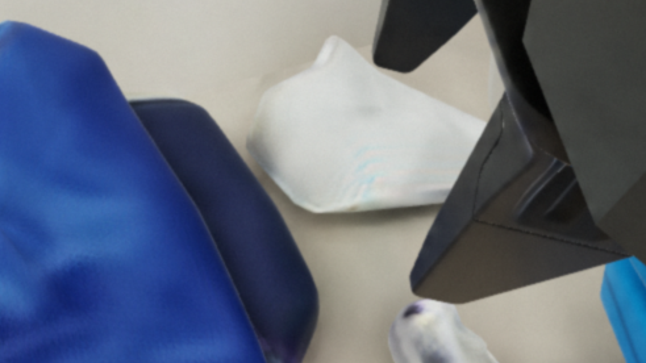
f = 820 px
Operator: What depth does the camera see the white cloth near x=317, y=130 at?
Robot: 15.2 in
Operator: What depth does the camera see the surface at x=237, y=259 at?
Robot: 11.9 in
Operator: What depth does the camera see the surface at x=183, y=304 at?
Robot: 10.3 in
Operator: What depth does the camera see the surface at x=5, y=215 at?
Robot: 10.7 in
